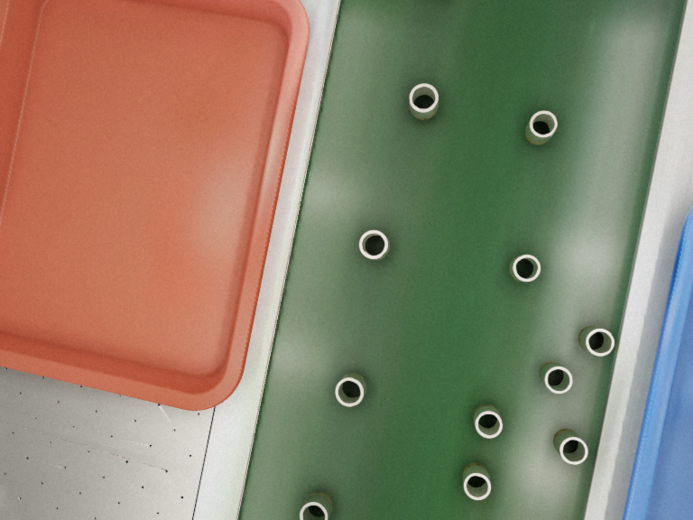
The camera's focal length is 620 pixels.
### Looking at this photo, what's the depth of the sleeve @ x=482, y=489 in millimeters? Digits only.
544

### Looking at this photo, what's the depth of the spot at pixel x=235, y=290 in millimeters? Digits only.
582

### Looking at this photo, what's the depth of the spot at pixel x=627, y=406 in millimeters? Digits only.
539

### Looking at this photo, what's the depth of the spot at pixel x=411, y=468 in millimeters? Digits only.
572

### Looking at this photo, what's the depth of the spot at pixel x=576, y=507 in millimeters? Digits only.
548

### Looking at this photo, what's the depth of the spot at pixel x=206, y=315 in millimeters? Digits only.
585

